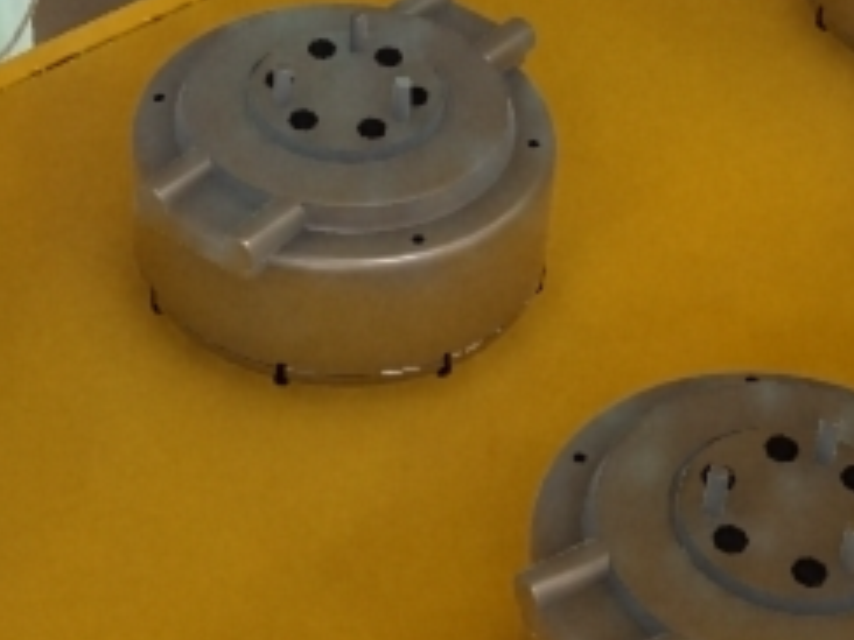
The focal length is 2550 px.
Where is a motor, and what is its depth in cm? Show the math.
Pixel: (372, 253)
Opposite edges: (133, 237), (555, 153)
Span in pixels = √((555 - 133)² + (237 - 153)²) = 430 px
Actual span ≈ 9.4 cm
Distance from the camera = focal length · actual span / span in pixels = 2550 · 9.4 / 430 = 55.7 cm
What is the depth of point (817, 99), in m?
0.640
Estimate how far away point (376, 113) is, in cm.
55.5
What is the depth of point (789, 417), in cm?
48.7
